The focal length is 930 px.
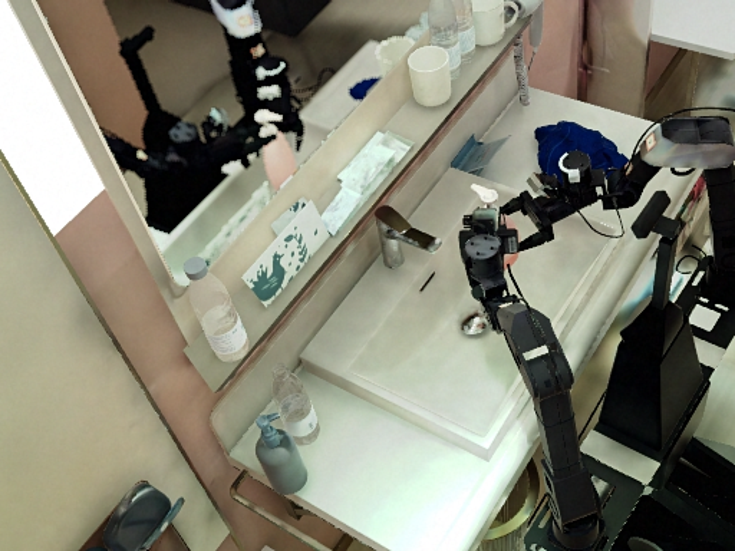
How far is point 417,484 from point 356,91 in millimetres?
735

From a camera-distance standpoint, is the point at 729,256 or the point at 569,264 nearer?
the point at 729,256

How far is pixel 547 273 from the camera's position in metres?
2.00

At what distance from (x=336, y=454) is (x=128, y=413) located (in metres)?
0.44

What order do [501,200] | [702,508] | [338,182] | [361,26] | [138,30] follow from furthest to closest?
[501,200] → [702,508] → [338,182] → [361,26] → [138,30]

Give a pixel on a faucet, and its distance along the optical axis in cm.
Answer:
(385, 217), 184.9 cm

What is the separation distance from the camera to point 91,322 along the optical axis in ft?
4.45

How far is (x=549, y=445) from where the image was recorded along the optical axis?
1.48 meters

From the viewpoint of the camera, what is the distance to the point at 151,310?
1.48 m

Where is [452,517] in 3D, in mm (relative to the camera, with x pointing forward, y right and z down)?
(1653, 152, 431)

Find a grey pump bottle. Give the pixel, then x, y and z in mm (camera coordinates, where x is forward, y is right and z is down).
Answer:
(276, 462), at (1635, -161, 330)

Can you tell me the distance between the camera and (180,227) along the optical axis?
144.6 centimetres

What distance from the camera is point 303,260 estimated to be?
1655 millimetres

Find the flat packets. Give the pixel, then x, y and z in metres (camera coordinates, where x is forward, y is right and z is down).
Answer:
[361,175], at (1.749, -0.012, -0.188)

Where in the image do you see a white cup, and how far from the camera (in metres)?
[432,83], 1.828 metres

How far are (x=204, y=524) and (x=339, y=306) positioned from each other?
50.9cm

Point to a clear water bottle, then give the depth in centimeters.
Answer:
[230, 342], 150.3 centimeters

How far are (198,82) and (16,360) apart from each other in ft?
1.55

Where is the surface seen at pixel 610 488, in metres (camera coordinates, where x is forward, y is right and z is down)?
(2.227, 0.584, 0.511)

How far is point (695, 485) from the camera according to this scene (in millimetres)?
2285

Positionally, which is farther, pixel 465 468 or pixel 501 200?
pixel 501 200

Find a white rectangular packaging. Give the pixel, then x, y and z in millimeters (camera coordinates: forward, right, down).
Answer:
[296, 248], at (1631, -125, -47)

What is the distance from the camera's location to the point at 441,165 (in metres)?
2.13
